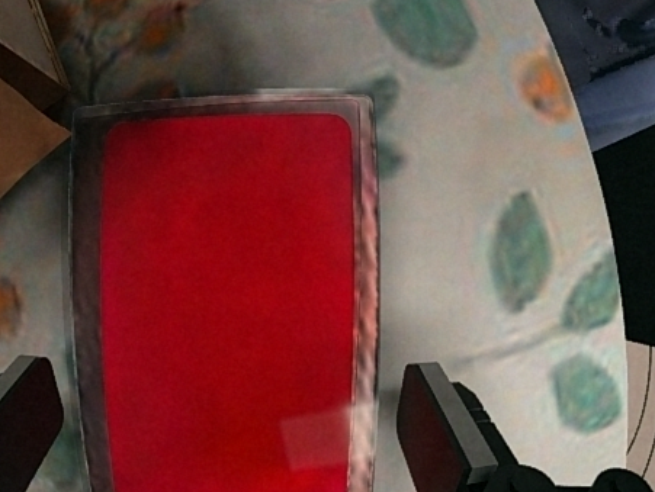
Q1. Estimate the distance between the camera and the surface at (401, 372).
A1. 4.7in.

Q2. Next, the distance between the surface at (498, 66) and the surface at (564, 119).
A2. 1.0in.

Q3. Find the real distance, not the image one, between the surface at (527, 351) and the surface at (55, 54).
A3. 7.0in.

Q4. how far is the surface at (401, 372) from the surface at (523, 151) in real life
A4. 2.9in.

